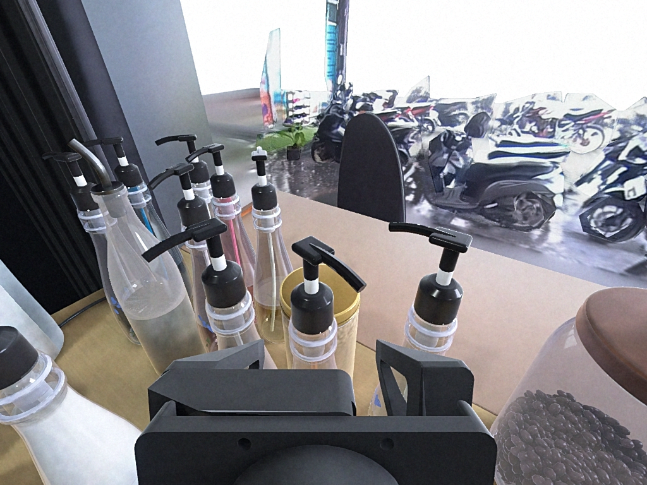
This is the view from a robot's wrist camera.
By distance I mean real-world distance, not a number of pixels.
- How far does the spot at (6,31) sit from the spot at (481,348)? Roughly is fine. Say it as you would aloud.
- one hundred three centimetres
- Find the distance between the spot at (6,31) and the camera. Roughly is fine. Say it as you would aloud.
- fifty-six centimetres
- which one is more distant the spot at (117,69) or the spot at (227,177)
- the spot at (117,69)
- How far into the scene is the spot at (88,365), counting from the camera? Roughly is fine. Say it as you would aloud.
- forty-three centimetres
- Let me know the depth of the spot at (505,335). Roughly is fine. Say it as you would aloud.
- forty-eight centimetres
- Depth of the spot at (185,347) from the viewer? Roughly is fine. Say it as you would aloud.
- thirty-nine centimetres
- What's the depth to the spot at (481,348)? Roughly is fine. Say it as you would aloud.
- forty-six centimetres
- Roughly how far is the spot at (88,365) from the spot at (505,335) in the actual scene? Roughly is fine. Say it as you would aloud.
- sixty-five centimetres
